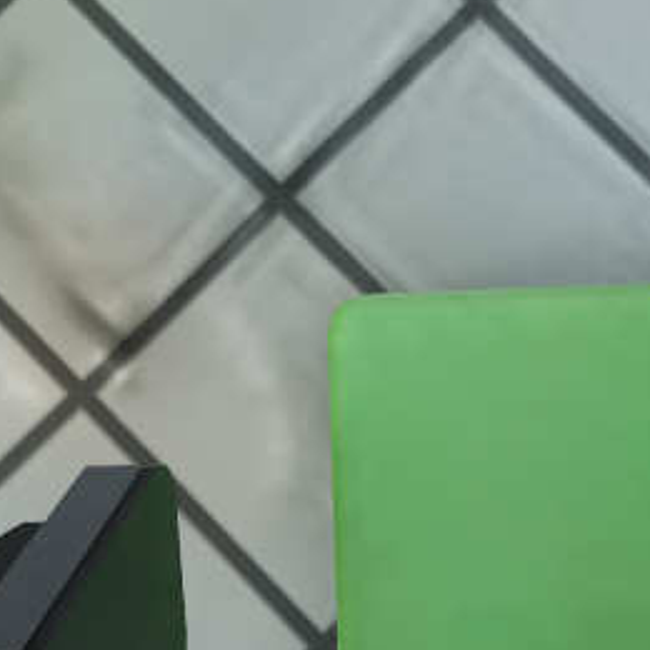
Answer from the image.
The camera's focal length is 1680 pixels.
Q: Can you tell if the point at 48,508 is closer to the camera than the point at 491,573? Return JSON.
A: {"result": false}
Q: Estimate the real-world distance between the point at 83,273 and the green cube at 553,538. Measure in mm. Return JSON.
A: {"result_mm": 87}
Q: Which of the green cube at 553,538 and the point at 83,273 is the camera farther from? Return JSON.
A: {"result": "point at 83,273"}
